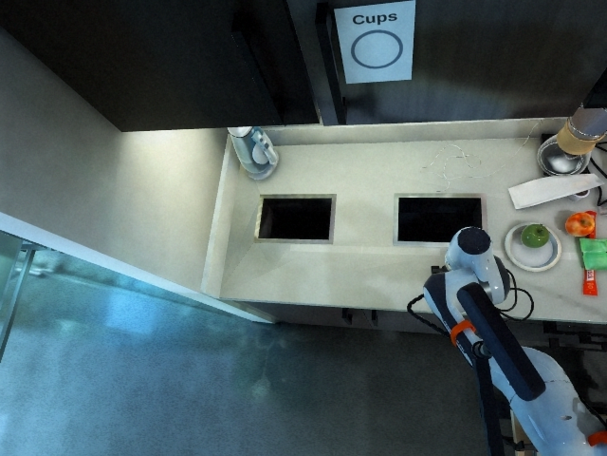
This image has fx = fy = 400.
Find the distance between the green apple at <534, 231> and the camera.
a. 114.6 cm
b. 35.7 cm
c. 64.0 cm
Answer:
a
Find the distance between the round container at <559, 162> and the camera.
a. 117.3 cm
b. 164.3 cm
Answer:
a
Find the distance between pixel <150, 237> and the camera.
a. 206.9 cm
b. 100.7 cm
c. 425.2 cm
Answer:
b
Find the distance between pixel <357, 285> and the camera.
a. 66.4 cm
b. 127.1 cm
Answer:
b
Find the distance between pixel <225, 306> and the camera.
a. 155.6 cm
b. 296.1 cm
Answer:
a
